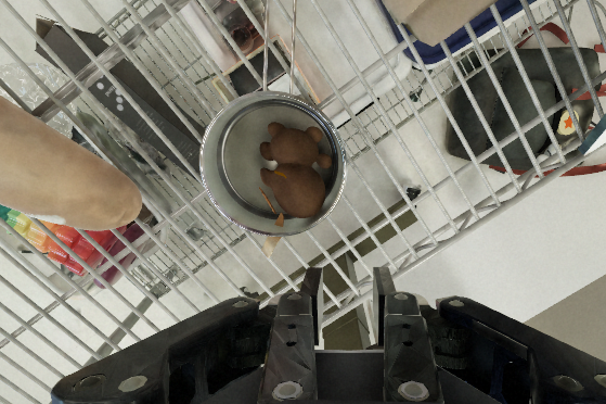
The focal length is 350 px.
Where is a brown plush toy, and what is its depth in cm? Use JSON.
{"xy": [299, 179], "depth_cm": 23.5}
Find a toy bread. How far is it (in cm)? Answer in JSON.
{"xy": [65, 179], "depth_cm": 20.1}
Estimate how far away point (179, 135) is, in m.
0.694
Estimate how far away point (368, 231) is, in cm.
28.6
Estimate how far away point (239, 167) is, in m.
0.258
